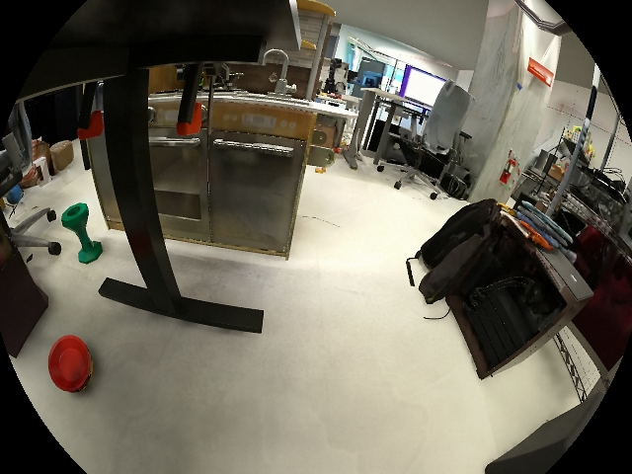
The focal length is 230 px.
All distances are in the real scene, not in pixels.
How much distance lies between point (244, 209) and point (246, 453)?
73.1cm

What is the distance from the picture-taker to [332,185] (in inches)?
62.71

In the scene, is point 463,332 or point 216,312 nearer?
point 216,312

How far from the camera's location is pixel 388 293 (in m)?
0.853

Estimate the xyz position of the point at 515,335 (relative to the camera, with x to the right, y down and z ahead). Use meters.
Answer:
(0.658, 0.323, 0.491)

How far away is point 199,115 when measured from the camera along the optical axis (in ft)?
1.055

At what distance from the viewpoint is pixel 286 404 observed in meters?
0.463

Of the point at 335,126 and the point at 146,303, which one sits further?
the point at 335,126

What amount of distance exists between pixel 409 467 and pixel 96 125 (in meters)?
1.094

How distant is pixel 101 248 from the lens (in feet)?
2.135

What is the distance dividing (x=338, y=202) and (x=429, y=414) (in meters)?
1.190

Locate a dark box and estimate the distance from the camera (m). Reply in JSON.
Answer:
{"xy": [500, 333], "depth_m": 0.560}

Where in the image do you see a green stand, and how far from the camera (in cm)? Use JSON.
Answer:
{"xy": [77, 221], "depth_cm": 49.5}

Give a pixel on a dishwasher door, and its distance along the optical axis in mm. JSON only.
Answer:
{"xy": [249, 197], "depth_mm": 729}

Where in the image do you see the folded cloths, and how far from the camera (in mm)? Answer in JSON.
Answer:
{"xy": [524, 224], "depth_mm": 503}

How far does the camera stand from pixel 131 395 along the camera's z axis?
1.125 ft

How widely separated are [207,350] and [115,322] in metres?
0.336

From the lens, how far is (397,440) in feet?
1.323

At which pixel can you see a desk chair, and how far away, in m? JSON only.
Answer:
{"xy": [447, 102], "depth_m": 1.338}

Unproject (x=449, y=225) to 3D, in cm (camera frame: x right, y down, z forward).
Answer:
(63.2, -5.4, 94.5)

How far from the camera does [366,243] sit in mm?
1100

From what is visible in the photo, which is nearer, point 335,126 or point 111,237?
point 111,237

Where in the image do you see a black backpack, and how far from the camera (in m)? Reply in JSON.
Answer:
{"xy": [441, 275], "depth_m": 0.800}
